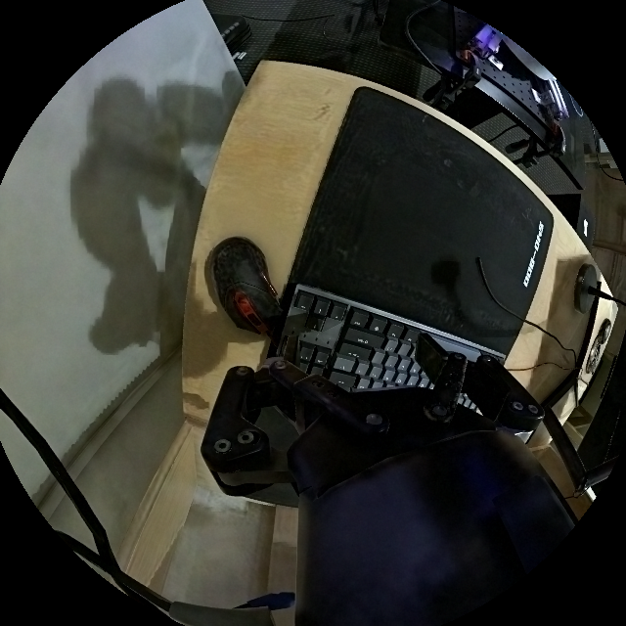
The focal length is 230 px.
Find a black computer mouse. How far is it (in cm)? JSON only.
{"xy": [245, 295], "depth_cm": 24.2}
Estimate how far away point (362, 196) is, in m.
0.241
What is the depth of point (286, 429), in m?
0.339
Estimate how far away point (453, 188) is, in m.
0.233
